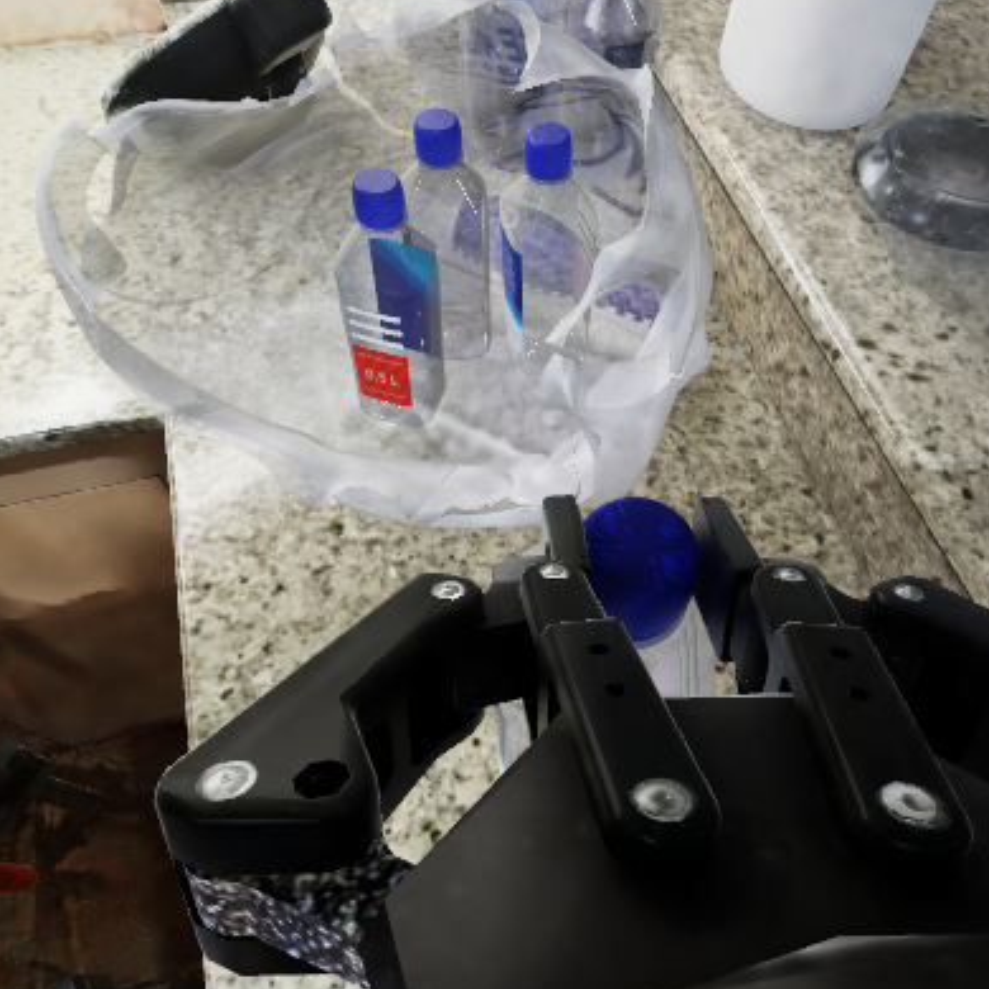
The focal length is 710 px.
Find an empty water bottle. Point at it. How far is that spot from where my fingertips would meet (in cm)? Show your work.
Where the fingertips would meet: pixel (630, 533), depth ≈ 16.9 cm
Empty water bottle: pixel (401, 358), depth ≈ 48.5 cm
Forward = object depth − fingertip depth = 48.5 − 16.9 = 31.6 cm
Right of the fingertips ≈ -11.7 cm
Down from the fingertips ≈ -13.9 cm
Straight-line distance = √(forward² + right² + down²) = √(31.6² + (-11.7)² + (-13.9)²) = 36.5 cm
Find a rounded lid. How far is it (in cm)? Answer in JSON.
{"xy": [947, 229], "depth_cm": 47.1}
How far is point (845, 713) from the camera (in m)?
0.085
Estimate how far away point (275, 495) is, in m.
0.524
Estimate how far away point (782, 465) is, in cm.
56.0
